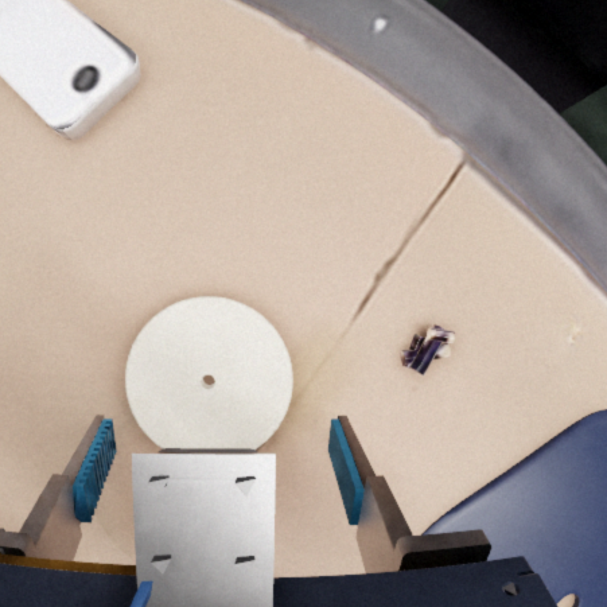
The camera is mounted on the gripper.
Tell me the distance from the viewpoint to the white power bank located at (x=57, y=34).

27.4 centimeters

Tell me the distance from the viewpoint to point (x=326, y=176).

32.1 centimeters

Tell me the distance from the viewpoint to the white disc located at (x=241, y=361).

29.4 centimeters

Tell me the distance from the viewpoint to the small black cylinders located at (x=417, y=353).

31.5 centimeters

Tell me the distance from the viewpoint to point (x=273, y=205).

31.6 centimeters

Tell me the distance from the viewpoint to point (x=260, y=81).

31.8 centimeters

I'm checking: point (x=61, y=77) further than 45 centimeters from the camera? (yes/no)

no

